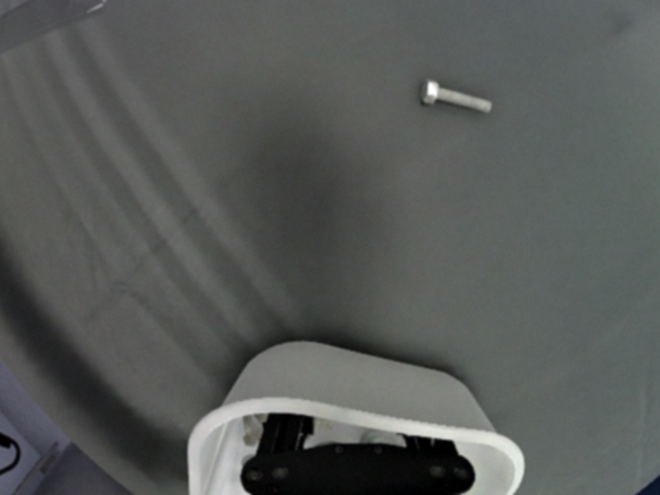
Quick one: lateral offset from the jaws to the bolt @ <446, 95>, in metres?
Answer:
About 0.038m to the right.
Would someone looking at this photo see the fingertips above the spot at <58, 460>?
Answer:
Yes.
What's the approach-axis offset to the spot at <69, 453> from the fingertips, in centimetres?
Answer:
About 2.0cm along the axis.
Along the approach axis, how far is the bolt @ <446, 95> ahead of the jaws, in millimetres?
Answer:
I'd say 8mm.
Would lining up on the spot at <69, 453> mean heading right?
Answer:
No.
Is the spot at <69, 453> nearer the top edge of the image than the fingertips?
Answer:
No.
